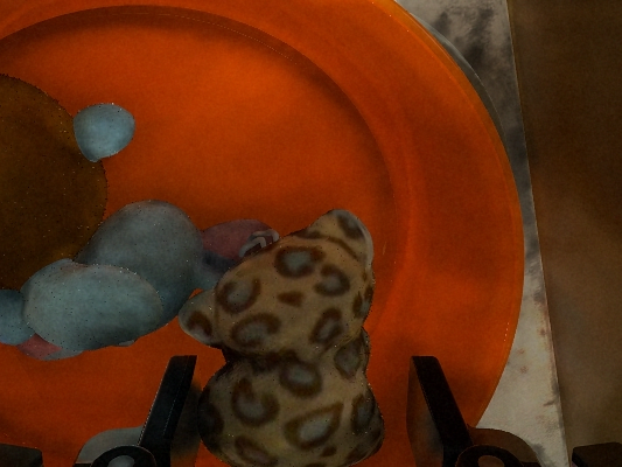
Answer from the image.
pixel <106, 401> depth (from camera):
176 mm
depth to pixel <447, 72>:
122 mm
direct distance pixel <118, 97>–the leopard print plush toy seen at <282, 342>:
69 mm
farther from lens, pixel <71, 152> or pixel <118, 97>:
Pixel <118, 97>
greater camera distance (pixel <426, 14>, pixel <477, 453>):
Pixel <426, 14>
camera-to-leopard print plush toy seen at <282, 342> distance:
132 mm
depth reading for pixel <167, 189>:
157 mm
